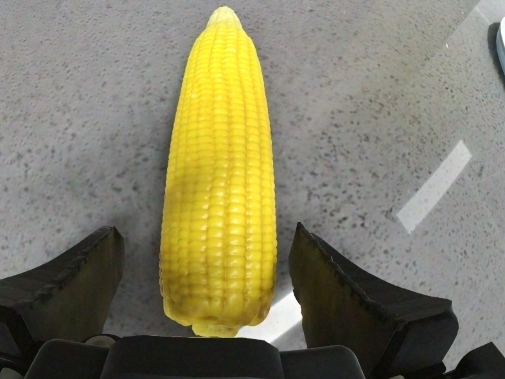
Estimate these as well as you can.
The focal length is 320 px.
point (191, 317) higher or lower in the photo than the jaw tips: Lower
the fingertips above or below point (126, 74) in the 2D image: Below
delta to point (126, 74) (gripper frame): Left: 5 cm, up: 6 cm and forward: 8 cm
